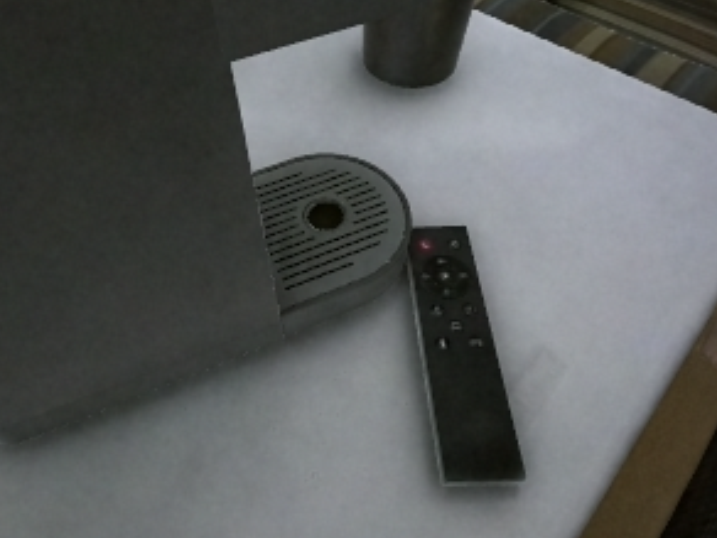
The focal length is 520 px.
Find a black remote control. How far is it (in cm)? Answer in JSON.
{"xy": [482, 433], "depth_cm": 26.0}
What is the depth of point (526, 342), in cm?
30.2
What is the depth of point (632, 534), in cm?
28.0
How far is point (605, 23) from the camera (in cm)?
85.5
